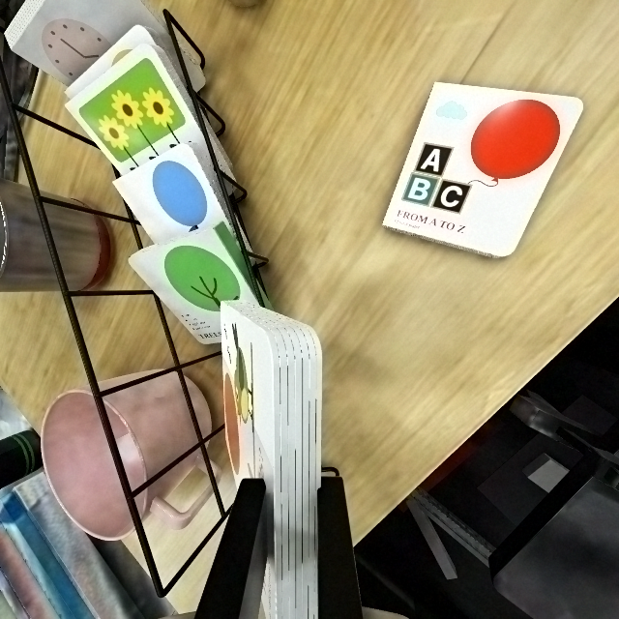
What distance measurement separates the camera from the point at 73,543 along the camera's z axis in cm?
33.9

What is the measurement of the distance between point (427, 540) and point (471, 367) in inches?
44.19

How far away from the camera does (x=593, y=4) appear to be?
149 millimetres

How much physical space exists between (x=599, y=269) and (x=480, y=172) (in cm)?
10.0

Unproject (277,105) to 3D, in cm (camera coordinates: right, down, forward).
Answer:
(-2.9, -18.2, 21.5)

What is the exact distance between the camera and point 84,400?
230 mm

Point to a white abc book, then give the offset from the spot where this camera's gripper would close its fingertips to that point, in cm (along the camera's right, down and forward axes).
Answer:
(494, 146), offset (12.8, -16.5, 9.2)

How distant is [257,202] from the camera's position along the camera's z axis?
228mm

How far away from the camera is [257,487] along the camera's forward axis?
6.2cm

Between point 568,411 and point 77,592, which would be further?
point 568,411

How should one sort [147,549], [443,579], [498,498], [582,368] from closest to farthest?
[147,549] < [582,368] < [498,498] < [443,579]

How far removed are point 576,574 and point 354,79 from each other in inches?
18.64

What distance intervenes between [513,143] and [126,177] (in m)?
0.280

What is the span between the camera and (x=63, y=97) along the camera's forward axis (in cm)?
29.6

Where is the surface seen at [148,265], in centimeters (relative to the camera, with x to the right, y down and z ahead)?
(-12.5, -3.4, 18.6)

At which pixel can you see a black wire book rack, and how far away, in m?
[68, 296], 0.154 m

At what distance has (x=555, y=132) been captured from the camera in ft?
0.490

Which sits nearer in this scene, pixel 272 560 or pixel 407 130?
pixel 272 560

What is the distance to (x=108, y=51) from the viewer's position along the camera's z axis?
0.552ft
